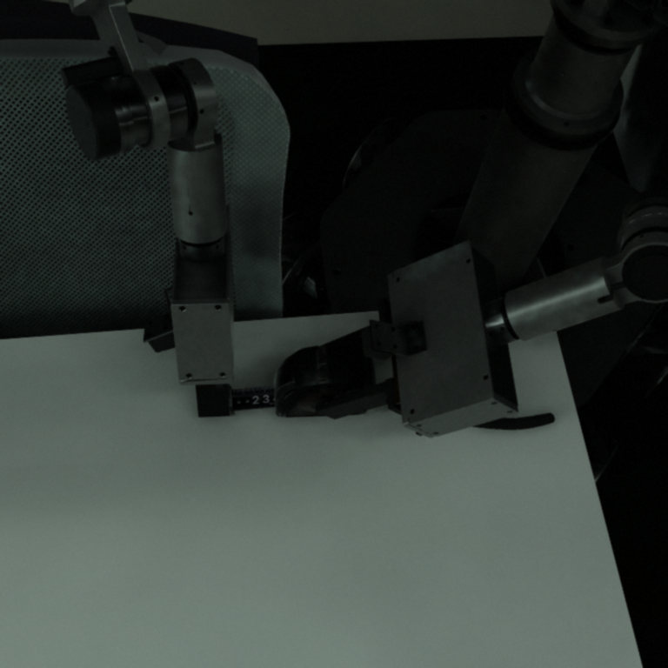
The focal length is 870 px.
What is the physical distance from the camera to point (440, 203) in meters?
1.45

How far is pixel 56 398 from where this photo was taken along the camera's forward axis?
0.81 metres

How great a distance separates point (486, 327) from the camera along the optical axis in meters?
0.69

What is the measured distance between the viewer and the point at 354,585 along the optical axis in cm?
76.2

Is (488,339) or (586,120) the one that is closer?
(488,339)

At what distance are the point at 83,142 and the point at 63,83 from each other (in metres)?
0.16

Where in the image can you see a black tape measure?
(321, 368)

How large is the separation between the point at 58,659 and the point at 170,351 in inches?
11.46

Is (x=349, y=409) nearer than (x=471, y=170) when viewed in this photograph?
Yes

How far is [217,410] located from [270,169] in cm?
22.6

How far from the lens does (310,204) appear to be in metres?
1.82

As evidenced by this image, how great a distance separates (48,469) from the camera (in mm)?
786

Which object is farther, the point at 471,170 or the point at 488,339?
the point at 471,170

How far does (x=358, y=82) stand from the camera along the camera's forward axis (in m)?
1.98

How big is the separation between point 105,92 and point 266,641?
46.2cm

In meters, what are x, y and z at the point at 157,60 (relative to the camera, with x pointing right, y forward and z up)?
(-0.145, 0.713, 0.225)

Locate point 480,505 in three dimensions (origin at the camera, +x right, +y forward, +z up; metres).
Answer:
(0.136, 0.802, -0.159)

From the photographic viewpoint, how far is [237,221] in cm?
80.5
